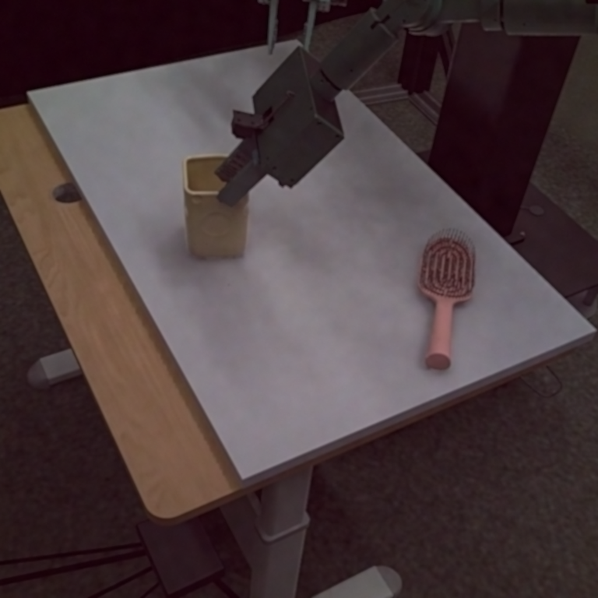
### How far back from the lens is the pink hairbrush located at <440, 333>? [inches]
37.8in

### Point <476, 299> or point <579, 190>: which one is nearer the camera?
point <476, 299>

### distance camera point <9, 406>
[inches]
64.5in

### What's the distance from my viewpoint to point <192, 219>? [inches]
39.8in

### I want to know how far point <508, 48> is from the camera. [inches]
47.0in

